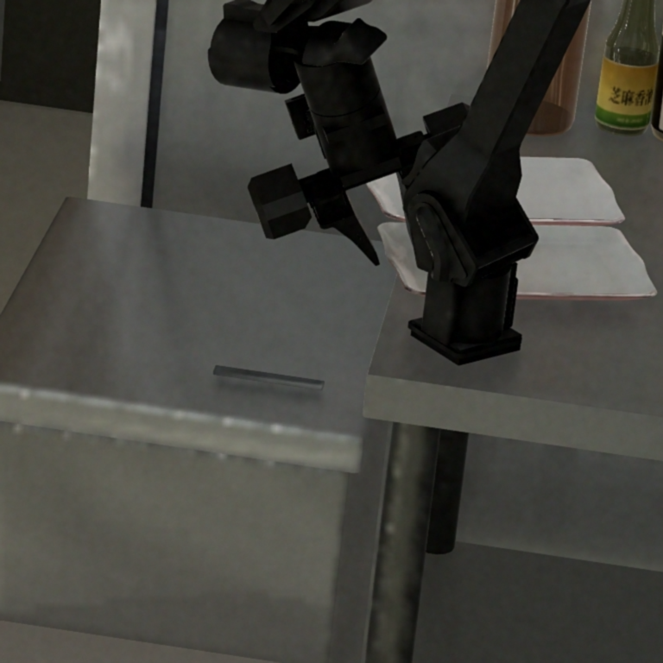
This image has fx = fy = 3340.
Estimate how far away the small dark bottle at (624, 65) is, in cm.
291.5
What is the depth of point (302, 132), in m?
2.622
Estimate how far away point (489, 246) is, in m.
2.499
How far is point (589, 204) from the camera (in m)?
2.818
